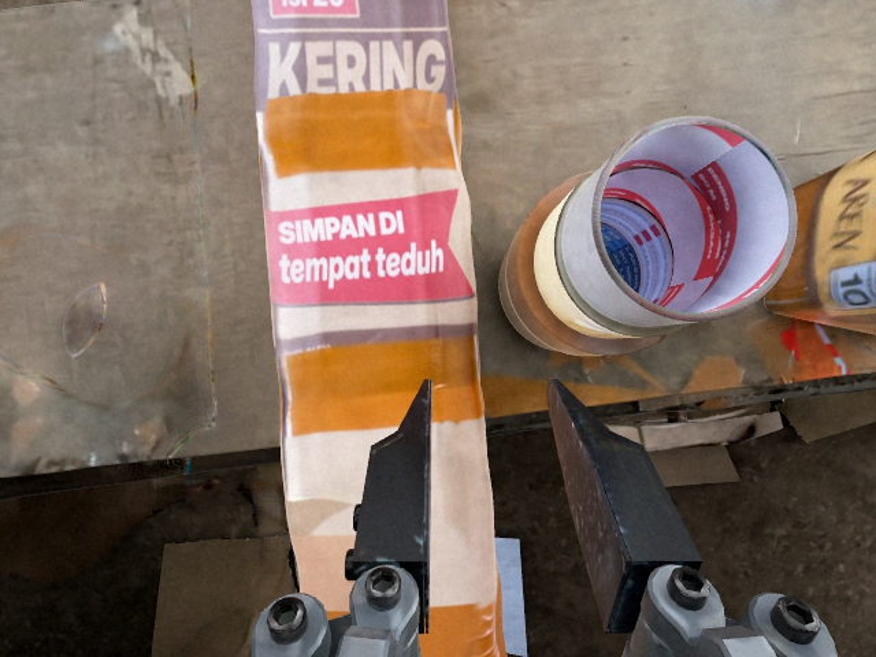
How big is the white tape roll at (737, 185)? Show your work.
Real size ≈ 8.0 cm
Opposite edges: (609, 157), (755, 303)
Size in pixels = sqrt((755 - 609)^2 + (303 - 157)^2) = 206 px
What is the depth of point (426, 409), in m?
0.114
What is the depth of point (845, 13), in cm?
38.7
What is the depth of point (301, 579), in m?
0.260
